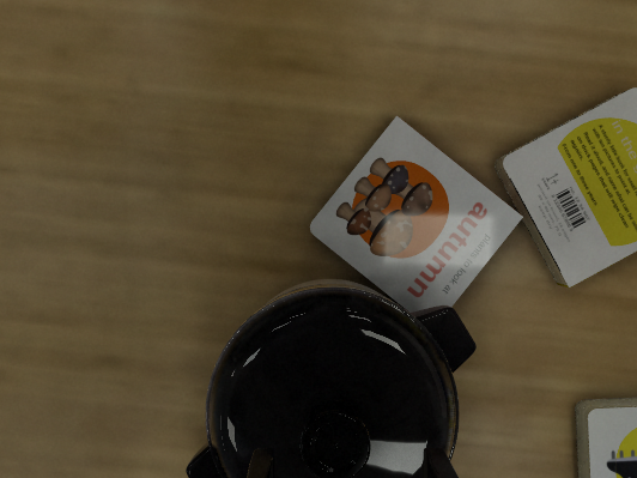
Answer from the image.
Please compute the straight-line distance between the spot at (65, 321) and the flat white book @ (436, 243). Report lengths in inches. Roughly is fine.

10

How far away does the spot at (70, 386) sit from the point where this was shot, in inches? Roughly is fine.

11

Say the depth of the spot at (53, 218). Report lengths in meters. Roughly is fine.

0.27

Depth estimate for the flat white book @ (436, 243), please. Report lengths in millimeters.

256

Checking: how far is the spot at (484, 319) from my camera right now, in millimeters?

271

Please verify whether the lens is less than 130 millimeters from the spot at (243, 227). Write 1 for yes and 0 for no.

0

